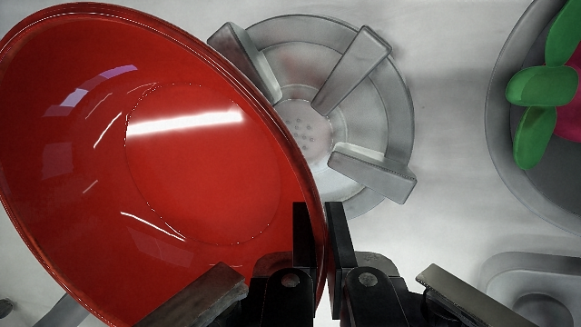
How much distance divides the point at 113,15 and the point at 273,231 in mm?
116

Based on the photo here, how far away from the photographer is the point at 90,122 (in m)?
0.175

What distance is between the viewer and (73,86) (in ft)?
0.515

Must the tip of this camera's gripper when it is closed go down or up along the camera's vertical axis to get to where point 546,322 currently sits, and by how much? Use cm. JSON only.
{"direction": "down", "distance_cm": 6.0}

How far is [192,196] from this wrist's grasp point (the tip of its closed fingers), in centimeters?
8.3

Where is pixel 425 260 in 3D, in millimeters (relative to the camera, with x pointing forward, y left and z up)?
(229, -90, -64)

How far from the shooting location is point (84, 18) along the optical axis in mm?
108

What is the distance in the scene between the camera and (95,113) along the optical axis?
0.173 metres

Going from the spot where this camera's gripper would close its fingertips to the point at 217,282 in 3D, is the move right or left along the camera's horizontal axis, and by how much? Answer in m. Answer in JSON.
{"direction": "left", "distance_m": 0.028}

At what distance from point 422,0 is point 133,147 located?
16.7 cm

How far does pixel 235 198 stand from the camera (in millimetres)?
179

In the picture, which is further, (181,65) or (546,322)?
(546,322)

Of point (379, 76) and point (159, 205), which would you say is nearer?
point (379, 76)

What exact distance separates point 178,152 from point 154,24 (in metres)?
0.089

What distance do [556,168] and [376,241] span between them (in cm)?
11.9

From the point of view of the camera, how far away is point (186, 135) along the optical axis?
6.80 inches

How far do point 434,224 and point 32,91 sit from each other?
22.3 cm

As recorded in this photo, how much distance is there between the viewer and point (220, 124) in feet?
0.536

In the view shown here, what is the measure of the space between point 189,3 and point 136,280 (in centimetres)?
16.2

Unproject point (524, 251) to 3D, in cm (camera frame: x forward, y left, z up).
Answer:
(20.6, -14.0, -5.2)

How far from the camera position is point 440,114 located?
18.8cm

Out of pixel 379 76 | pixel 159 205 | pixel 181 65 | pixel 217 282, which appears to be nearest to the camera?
pixel 217 282

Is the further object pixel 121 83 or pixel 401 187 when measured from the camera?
pixel 401 187

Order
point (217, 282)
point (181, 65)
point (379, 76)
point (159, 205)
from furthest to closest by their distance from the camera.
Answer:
1. point (159, 205)
2. point (379, 76)
3. point (181, 65)
4. point (217, 282)

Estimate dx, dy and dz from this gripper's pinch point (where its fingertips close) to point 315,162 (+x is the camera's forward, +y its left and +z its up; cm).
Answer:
(7.3, -0.5, 2.4)

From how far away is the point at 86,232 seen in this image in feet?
0.618

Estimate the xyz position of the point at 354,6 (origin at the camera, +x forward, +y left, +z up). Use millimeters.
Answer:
(178, -33, 81)
